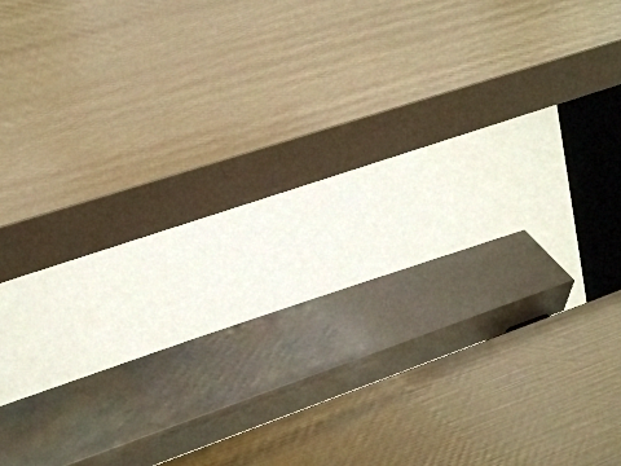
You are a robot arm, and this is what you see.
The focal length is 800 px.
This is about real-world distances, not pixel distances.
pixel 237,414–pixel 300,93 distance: 14.3 centimetres
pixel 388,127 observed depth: 17.3 centimetres
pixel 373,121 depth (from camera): 17.0 centimetres
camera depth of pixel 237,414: 28.0 centimetres
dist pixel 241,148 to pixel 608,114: 17.9 centimetres
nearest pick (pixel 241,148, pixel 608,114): pixel 241,148
